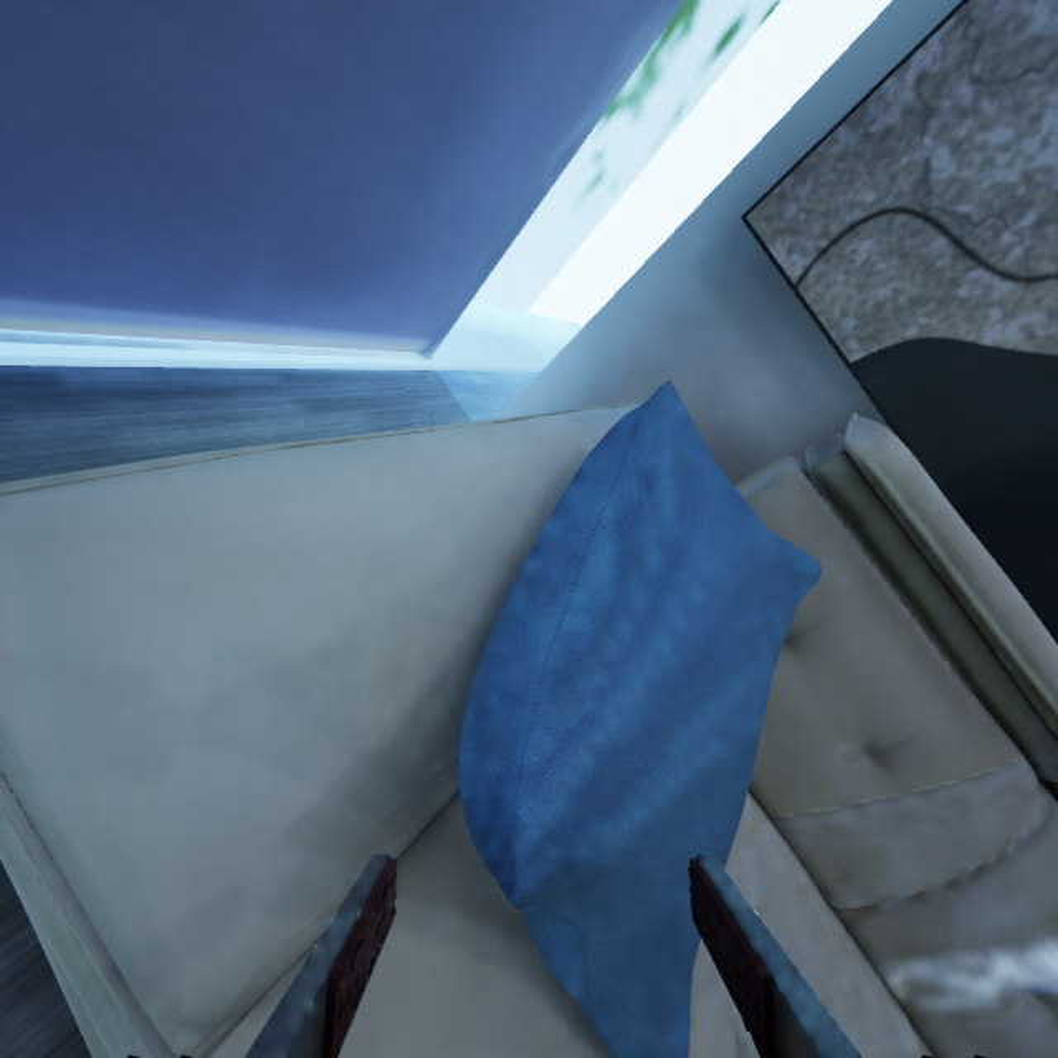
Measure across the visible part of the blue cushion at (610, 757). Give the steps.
Actual span ≈ 39.5 cm
Edges: (552, 971), (700, 434)
Span in the image = sqrt((700 - 552)^2 + (971 - 434)^2) = 557 px
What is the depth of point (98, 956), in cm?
18.8
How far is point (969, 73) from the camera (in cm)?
60.1
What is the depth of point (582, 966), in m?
0.244
